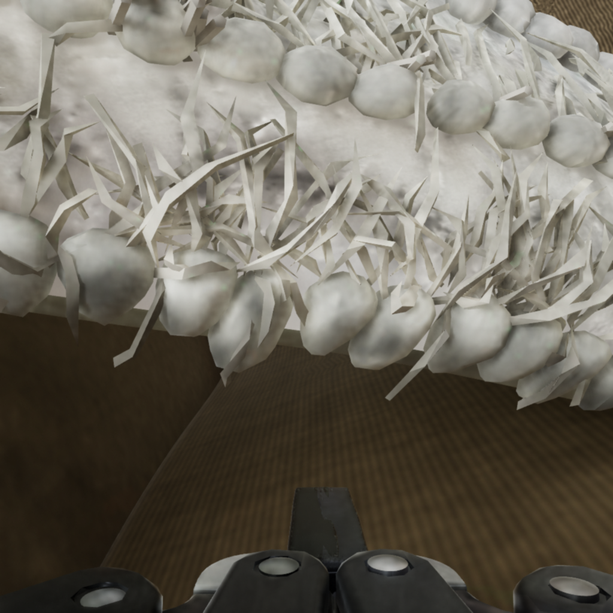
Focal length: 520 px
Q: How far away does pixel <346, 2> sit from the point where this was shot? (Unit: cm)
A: 11 cm.
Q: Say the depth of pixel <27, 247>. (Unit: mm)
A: 92 mm.
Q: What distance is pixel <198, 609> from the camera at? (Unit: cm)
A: 6 cm.
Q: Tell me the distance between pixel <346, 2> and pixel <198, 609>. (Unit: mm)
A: 117 mm.
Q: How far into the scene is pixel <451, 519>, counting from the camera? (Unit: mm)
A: 153 mm.
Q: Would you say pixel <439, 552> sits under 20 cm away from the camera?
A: Yes.
